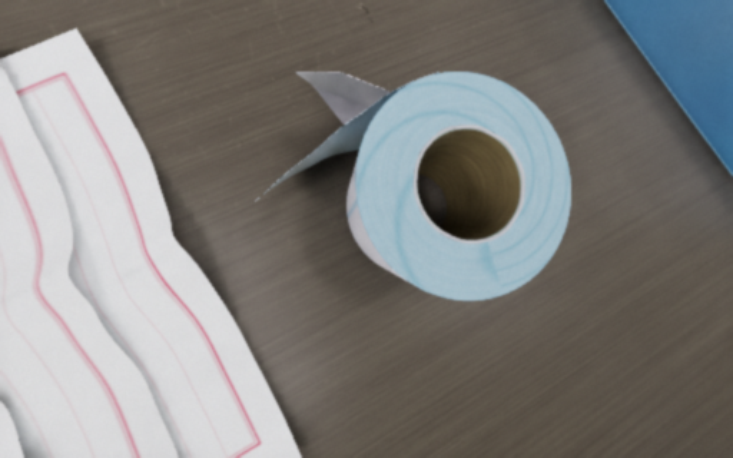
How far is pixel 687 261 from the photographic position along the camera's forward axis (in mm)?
175

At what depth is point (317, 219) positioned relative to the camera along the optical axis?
0.14 m

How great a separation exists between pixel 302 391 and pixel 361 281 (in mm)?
70

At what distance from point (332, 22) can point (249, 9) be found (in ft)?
0.16

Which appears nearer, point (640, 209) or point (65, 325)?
point (65, 325)

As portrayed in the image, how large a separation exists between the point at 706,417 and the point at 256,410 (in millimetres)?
314

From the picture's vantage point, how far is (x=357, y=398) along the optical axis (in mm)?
137

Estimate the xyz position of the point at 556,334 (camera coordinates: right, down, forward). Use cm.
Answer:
(12.8, 7.1, 15.7)

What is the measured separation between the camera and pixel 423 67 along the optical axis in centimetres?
15.3

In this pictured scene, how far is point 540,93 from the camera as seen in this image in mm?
165

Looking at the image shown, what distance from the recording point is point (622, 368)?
0.16 meters

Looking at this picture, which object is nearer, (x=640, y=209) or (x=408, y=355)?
(x=408, y=355)

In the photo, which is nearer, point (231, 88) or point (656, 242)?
point (231, 88)

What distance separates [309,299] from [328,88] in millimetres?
111

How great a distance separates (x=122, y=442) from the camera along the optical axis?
4.51 inches

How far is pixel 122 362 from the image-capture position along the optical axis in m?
0.12

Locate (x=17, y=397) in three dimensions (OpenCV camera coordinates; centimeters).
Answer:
(-16.4, 7.9, 11.0)

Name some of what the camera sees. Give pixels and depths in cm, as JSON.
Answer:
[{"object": "light blue label roll", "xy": [481, 115], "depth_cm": 8.9}, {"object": "white document sheet", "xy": [122, 269], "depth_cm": 11.5}]
